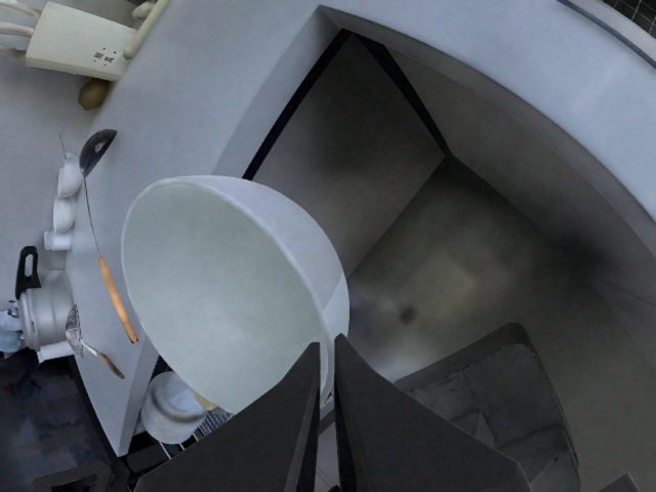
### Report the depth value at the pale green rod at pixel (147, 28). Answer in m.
Looks like 0.381 meters.

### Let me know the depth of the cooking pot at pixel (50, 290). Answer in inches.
Estimated at 24.1 inches.

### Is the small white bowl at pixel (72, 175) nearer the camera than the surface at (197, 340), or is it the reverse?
Closer: the surface at (197, 340)

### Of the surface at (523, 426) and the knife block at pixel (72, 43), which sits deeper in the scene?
The surface at (523, 426), it's more distant.

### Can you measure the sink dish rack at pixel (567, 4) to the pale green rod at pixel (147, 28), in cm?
Estimated: 61.6 centimeters.

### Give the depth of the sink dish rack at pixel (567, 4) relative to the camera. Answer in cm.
About 10.1 centimeters.

